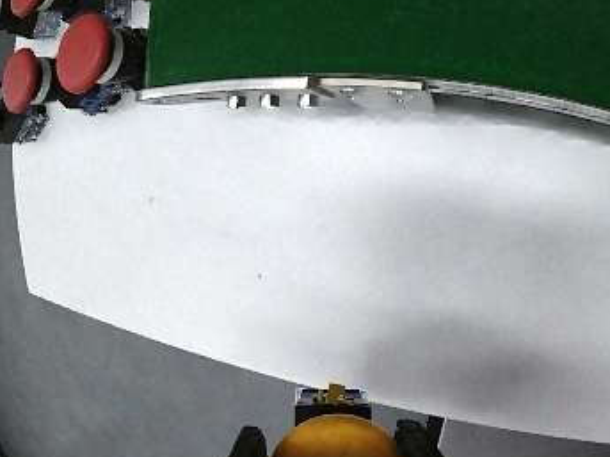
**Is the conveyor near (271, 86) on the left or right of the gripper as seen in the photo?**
Left

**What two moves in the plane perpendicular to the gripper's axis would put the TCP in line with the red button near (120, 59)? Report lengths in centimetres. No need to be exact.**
9 cm left, 12 cm up

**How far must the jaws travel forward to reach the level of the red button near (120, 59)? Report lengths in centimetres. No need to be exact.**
~9 cm

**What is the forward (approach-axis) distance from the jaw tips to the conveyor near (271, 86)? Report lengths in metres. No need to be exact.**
~0.05 m

